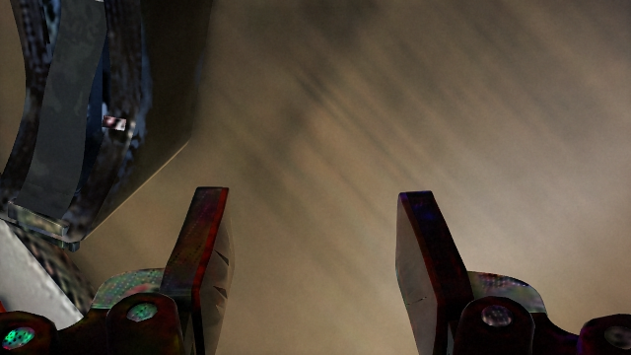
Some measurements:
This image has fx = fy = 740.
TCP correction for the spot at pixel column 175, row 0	Left by 4.7 centimeters / up by 1.5 centimeters
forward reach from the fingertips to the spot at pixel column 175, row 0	10.5 centimeters
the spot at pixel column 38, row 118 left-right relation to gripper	Left
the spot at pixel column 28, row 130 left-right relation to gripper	Left
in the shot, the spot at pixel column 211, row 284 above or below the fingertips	Below
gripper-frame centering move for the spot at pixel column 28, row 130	Left by 10.3 centimeters / down by 3.0 centimeters
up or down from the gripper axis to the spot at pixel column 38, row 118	Down
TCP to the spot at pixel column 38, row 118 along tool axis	10.0 centimeters
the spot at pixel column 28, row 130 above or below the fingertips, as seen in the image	Above
